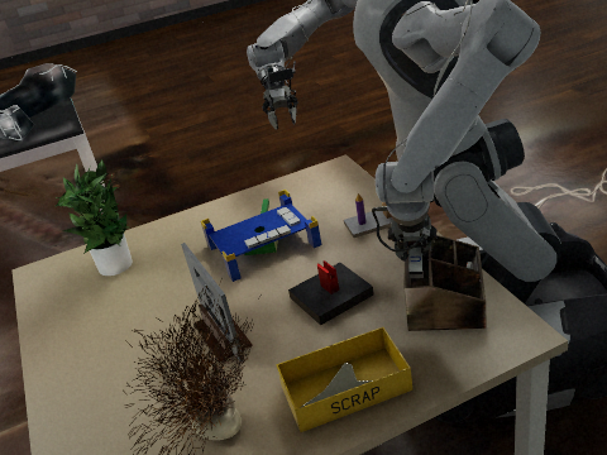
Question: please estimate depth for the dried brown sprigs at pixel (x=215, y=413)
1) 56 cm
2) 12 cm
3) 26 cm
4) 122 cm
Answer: 4)

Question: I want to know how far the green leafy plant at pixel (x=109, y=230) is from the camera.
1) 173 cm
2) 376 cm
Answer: 1)

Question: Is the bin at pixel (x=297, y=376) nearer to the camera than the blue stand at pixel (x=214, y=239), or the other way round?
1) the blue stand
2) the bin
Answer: 2)

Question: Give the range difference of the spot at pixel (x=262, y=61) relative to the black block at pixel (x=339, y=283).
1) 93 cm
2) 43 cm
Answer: 2)

